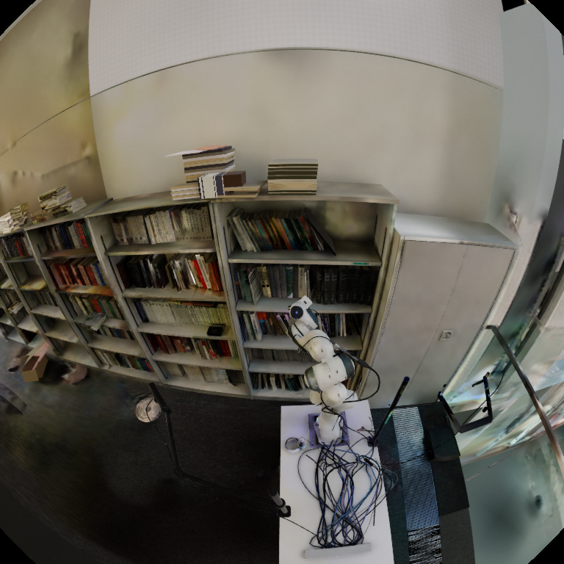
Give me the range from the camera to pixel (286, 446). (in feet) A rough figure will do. 4 feet
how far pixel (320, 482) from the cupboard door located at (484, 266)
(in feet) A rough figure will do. 5 feet
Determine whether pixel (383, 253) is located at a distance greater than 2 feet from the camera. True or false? true
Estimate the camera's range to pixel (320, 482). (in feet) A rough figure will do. 4 feet
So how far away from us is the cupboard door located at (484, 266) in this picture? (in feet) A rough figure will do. 4 feet
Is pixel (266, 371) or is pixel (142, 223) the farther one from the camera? pixel (266, 371)
